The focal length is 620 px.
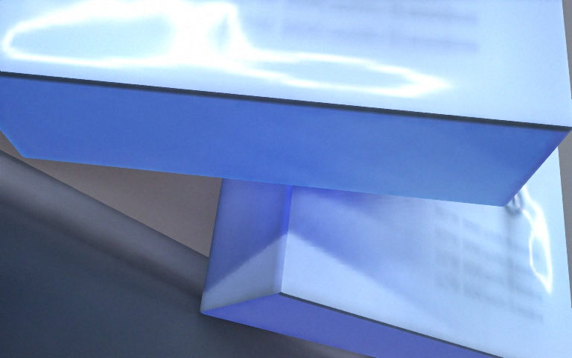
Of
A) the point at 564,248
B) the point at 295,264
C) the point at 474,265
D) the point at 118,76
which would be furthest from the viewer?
the point at 564,248

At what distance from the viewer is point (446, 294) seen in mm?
128

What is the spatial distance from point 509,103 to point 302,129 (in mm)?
29

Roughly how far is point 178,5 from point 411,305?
0.071m

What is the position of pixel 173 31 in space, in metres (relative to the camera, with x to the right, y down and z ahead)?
(-0.016, -0.021, 0.090)

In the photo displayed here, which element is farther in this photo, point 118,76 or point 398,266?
point 398,266

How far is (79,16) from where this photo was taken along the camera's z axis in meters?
0.091

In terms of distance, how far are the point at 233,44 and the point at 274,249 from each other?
3.8 centimetres

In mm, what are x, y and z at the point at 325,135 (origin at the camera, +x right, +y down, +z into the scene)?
(6, -7, 93)

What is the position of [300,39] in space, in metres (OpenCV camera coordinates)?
(0.002, -0.020, 0.089)

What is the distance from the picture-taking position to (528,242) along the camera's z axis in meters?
0.151

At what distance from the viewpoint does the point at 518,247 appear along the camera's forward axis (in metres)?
0.148

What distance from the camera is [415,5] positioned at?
92 mm

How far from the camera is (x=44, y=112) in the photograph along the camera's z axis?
96 mm

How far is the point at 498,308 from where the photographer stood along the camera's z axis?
0.137 m

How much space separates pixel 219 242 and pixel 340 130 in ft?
0.156

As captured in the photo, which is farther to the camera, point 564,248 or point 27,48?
point 564,248

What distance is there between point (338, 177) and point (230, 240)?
0.099ft

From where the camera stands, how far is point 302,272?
0.107m

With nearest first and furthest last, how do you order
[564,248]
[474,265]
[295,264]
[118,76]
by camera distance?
1. [118,76]
2. [295,264]
3. [474,265]
4. [564,248]

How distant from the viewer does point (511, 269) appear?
0.144m
